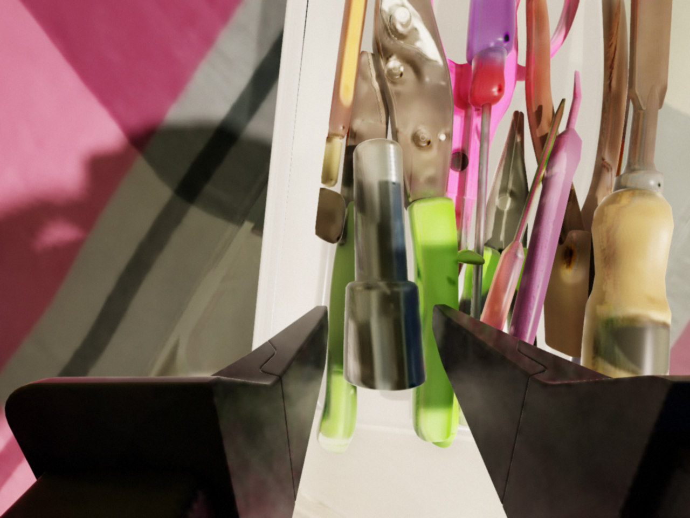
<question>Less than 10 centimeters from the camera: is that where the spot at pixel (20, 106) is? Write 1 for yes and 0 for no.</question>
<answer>0</answer>
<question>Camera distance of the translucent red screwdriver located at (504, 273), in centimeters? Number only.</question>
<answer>12.1</answer>
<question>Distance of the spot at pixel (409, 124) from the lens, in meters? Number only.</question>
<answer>0.125</answer>
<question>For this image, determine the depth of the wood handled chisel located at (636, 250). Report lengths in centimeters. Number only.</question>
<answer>10.2</answer>
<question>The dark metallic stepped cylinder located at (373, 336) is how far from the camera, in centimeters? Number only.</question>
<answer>10.1</answer>
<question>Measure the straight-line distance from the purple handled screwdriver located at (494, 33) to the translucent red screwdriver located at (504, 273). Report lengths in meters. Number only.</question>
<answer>0.101</answer>
